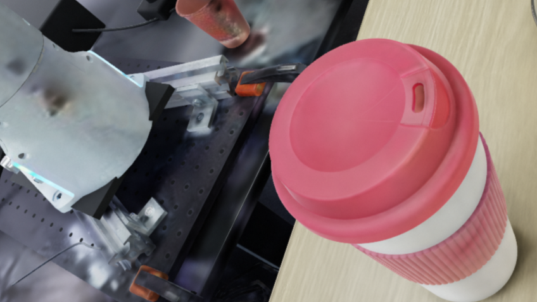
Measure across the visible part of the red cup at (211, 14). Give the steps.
True size ≈ 5.9 cm
Opposite edges: (195, 24), (234, 1)
Size in the image = √((234 − 195)² + (24 − 1)²) = 45 px
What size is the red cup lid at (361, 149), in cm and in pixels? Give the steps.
True size ≈ 9.3 cm
Opposite edges: (293, 217), (449, 62)
Size in the image = √((449 − 293)² + (217 − 62)²) = 220 px
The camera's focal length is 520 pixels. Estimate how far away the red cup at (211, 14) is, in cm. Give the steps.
Distance = focal length × true size ÷ size in the image = 520 × 5.9 ÷ 45 = 68.2 cm
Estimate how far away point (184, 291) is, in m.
0.472
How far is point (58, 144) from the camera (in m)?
0.529
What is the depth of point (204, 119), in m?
0.623
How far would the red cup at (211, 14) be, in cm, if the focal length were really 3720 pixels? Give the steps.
Distance = focal length × true size ÷ size in the image = 3720 × 5.9 ÷ 45 = 487.7 cm
